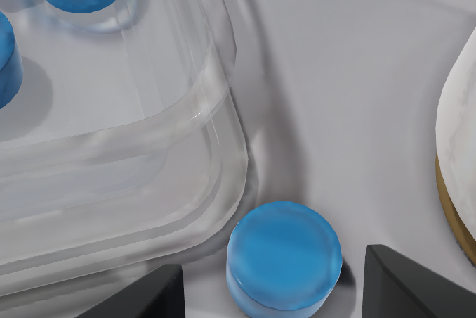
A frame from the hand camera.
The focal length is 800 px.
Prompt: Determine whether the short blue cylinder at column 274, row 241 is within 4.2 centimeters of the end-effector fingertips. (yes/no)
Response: yes

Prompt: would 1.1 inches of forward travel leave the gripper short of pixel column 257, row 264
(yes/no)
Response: no

